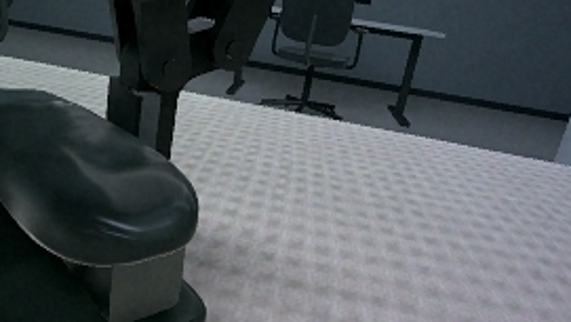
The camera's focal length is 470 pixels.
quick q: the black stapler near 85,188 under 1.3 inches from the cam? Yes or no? no
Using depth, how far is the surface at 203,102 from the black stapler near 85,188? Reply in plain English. The distance is about 9.3 inches.
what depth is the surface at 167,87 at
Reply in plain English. It's about 4.5 inches away.
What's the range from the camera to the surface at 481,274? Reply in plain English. Roughly 6.3 inches from the viewpoint.
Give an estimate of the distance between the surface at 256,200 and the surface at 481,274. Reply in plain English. Best guess: 3.0 inches.
